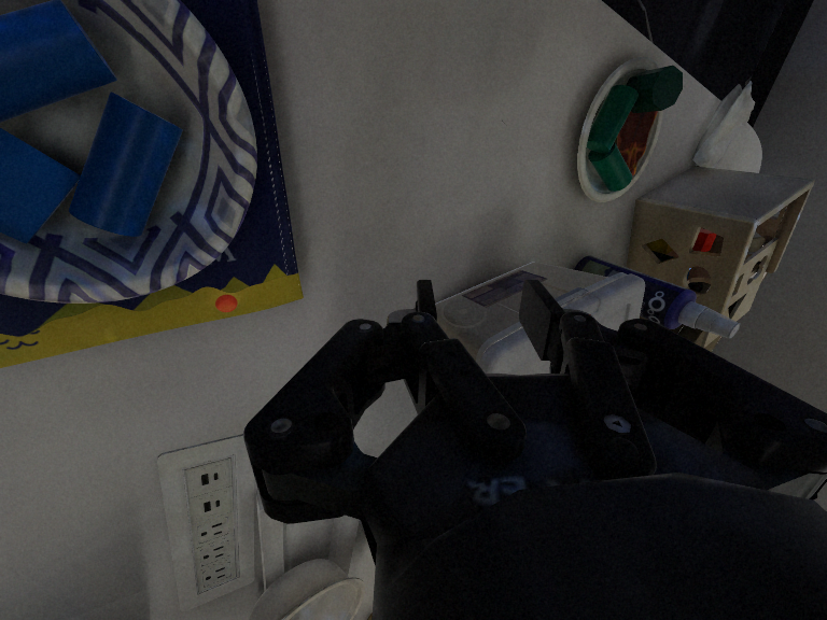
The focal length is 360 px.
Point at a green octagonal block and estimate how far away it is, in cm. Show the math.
Position in the image: (655, 92)
Edge pixels: (653, 68), (659, 110)
Apparent span = √((659 - 653)² + (110 - 68)²) = 42 px
Physical span ≈ 4.3 cm
Distance = focal length · physical span / apparent span = 360 · 4.3 / 42 = 36.9 cm
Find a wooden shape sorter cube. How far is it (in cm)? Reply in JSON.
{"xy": [751, 209], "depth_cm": 43.2}
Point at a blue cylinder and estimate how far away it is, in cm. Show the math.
Position in the image: (117, 160)
Edge pixels: (100, 229), (147, 109)
Apparent span = √((147 - 100)² + (229 - 109)²) = 129 px
Physical span ≈ 6.0 cm
Distance = focal length · physical span / apparent span = 360 · 6.0 / 129 = 16.7 cm
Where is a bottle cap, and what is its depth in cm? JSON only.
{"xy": [705, 324], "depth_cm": 39.3}
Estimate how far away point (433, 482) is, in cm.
7.1
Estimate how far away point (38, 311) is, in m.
0.199
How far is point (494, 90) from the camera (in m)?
0.331
